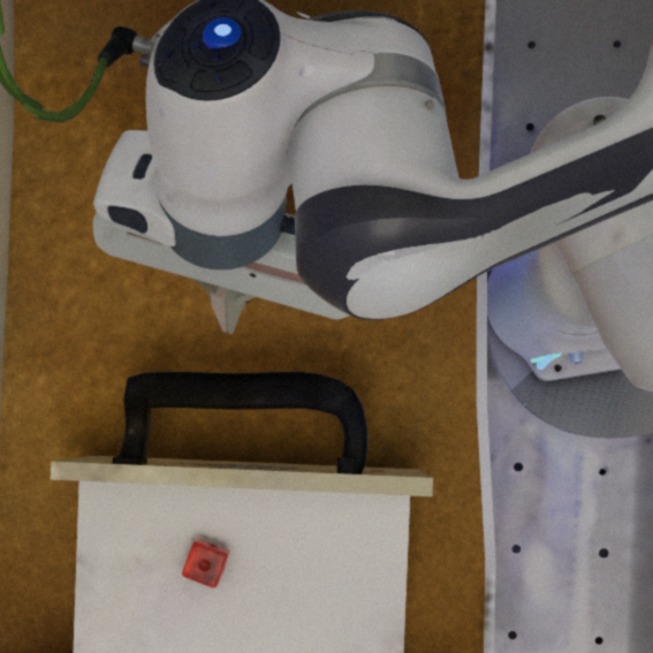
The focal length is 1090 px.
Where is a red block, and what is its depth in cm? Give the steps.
Position in the image: (213, 560)
Edge pixels: (187, 556), (224, 570)
Apparent size = √((224 − 187)² + (570 − 556)²) = 40 px
Actual size ≈ 3.4 cm
Depth = focal length × actual size ÷ apparent size = 1090 × 3.4 ÷ 40 = 92.7 cm
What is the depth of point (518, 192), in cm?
58.2
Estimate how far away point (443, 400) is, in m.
1.082
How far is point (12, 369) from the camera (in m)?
1.127
